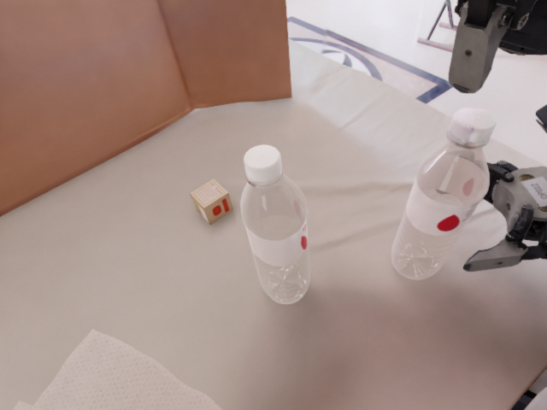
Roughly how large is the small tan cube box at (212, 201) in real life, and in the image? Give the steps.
Physical size: about 5.7 cm
Edge pixels: (202, 186), (222, 217)
Apparent size = sqrt((222 - 202)^2 + (217 - 186)^2) = 37 px
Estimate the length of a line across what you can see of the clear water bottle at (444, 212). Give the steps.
Physical size: about 6.2 cm
Edge pixels: (410, 192), (465, 225)
Apparent size = sqrt((465 - 410)^2 + (225 - 192)^2) = 64 px
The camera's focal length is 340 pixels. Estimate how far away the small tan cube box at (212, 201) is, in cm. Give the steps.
Depth = focal length * physical size / apparent size = 340 * 5.7 / 37 = 52.4 cm
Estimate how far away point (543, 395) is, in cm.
23.4
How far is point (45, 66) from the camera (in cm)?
51.7
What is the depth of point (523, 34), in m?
0.231
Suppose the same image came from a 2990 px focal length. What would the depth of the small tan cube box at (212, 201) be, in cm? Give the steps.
Depth = focal length * physical size / apparent size = 2990 * 5.7 / 37 = 460.6 cm
